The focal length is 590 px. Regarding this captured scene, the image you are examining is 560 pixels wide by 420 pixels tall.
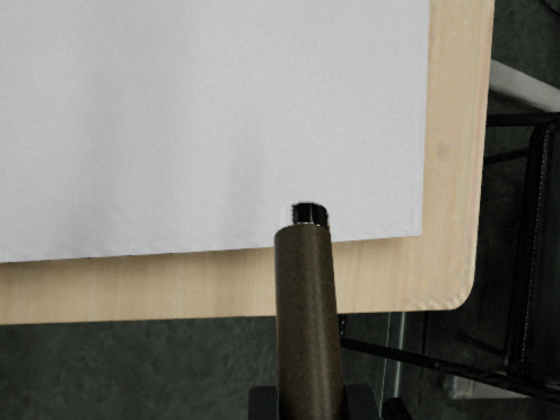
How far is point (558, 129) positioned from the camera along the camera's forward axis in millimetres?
855

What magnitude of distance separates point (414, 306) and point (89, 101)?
10.09 inches

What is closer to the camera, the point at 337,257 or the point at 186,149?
the point at 186,149

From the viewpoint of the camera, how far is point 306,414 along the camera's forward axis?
0.506 feet

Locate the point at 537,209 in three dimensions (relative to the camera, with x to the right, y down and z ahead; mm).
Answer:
(363, -1, 844)

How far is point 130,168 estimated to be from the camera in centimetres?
25.6

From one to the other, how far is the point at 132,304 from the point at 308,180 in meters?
0.111

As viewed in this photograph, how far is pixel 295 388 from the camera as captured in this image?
15.9 centimetres

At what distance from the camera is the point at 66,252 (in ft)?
0.787

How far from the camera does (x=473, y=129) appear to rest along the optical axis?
433 mm

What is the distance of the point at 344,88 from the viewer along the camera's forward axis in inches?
12.94

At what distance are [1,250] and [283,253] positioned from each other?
11.7cm

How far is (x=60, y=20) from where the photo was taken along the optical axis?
237 millimetres

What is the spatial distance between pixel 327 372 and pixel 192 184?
137 mm

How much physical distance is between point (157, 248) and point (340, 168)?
0.117 m

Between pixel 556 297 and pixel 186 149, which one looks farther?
pixel 556 297

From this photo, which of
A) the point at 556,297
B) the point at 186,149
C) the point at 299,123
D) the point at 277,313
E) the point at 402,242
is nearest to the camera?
the point at 277,313

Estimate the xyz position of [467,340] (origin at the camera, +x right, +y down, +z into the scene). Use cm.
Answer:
(43.6, 30.3, 137.8)

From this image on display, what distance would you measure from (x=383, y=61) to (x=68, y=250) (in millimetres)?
208

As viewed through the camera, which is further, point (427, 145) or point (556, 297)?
point (556, 297)

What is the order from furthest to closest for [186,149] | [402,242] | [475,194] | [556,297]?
[556,297]
[475,194]
[402,242]
[186,149]

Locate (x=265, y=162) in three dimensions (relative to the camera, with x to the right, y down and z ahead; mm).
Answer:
(-7, -24, 299)

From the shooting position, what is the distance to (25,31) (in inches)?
9.01
